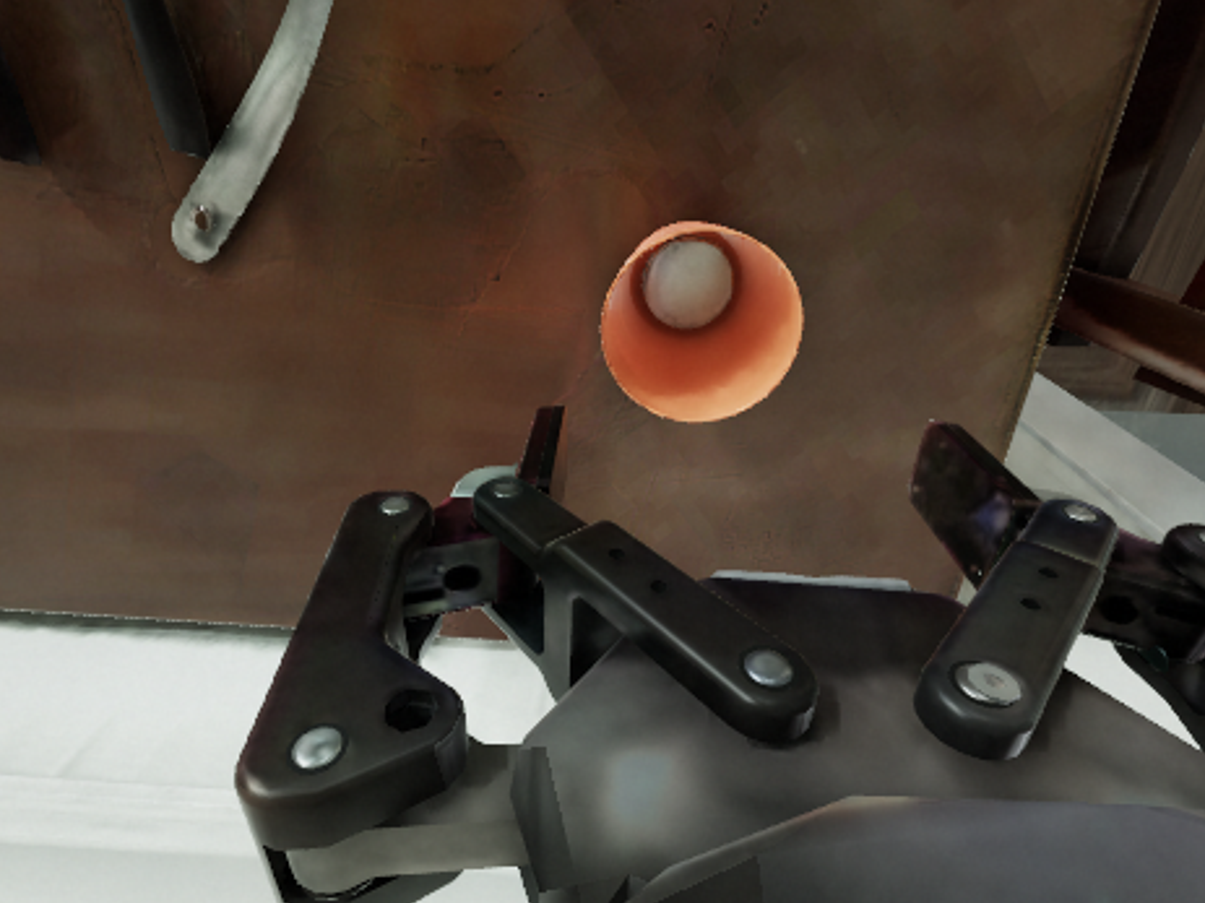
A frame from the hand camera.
[request] In the real world, how wide is the orange cup at (638,342)? [inches] Round it.
[reply] 3 in
[request] Please report the distance between the lens and the orange cup at (638,342). [inches] Round it.
[reply] 12 in
